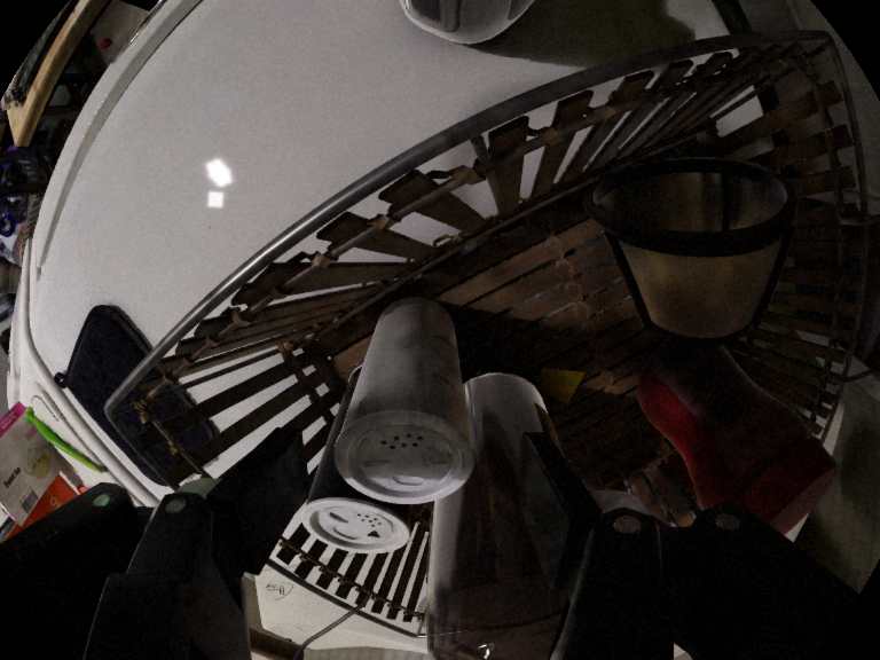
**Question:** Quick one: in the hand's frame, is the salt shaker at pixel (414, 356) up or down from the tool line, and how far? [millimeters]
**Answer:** up 24 mm

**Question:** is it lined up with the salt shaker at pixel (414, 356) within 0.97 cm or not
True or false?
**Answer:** false

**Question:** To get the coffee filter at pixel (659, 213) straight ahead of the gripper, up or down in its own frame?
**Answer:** up

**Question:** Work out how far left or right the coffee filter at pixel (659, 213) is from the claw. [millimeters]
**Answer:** right 120 mm

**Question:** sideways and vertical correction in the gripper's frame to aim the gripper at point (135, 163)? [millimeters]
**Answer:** left 185 mm, up 134 mm

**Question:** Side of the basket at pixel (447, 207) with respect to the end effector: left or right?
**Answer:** right

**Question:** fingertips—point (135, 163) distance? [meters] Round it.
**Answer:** 0.24 m

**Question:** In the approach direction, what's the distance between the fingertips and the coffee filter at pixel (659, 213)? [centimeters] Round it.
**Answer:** 6 cm

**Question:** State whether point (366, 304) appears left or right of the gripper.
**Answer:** left

